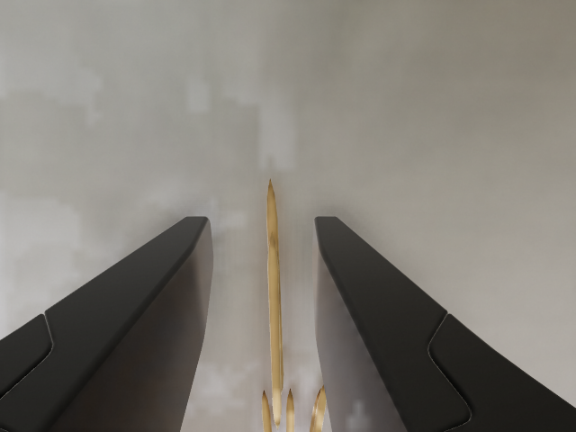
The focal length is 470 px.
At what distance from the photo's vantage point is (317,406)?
0.119 meters

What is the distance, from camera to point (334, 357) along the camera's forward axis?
6.2 centimetres

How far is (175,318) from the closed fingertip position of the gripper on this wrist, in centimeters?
2.7

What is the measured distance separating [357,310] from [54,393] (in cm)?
3.0

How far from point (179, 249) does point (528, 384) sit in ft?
0.151

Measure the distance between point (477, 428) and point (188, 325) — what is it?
0.144 ft

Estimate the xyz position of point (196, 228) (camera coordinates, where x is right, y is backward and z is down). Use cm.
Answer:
(-1.5, -7.5, 0.2)

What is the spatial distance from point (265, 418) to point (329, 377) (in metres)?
0.065

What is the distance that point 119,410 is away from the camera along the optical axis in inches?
1.88

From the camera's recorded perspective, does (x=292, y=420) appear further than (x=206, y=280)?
Yes

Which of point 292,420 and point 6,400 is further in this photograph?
point 292,420

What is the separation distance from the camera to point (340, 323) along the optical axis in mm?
57

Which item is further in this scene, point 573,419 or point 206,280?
point 206,280

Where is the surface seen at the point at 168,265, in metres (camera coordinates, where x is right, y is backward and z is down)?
(-0.016, -0.062, 0.007)

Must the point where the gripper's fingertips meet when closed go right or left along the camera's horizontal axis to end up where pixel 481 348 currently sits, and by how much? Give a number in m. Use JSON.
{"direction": "right", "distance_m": 0.023}

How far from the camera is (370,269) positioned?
61 millimetres

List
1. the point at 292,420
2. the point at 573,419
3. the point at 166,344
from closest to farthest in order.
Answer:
the point at 573,419 < the point at 166,344 < the point at 292,420

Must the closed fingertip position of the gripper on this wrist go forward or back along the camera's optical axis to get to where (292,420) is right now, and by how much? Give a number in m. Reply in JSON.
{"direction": "forward", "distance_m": 0.038}

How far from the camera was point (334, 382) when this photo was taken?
63mm

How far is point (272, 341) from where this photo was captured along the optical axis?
0.350 feet

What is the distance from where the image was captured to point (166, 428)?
62 mm

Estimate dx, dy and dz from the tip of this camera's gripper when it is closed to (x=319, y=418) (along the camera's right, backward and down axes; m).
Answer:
(0.013, -0.035, 0.047)

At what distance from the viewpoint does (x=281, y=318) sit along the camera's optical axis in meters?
0.107

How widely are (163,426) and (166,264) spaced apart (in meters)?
0.021

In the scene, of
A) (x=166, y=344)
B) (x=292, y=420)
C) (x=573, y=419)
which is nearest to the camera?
(x=573, y=419)

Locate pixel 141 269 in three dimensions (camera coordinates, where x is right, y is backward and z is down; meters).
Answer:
(-0.019, -0.061, 0.007)
